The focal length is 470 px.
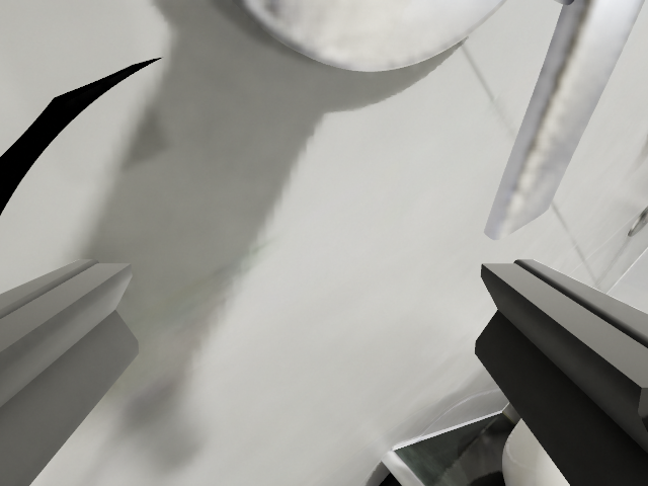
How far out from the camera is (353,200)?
0.666 feet

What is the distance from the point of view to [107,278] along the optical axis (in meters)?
0.093

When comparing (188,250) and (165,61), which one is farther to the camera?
(188,250)

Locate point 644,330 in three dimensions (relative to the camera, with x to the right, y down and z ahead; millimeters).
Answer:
(45, 12, 67)

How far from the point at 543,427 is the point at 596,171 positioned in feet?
1.265

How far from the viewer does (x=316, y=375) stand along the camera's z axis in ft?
0.936

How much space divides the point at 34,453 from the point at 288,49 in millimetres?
115

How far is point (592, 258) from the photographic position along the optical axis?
611mm

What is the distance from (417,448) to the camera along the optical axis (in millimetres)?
571

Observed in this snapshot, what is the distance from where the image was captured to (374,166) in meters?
0.198

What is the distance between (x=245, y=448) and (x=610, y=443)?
253mm

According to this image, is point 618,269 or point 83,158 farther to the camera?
point 618,269

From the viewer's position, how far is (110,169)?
0.125 meters

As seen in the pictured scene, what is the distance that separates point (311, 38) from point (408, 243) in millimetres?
149

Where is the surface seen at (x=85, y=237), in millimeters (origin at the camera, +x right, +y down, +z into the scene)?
(-67, -2, 132)

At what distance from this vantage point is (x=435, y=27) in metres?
0.158

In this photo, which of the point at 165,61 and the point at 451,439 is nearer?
the point at 165,61
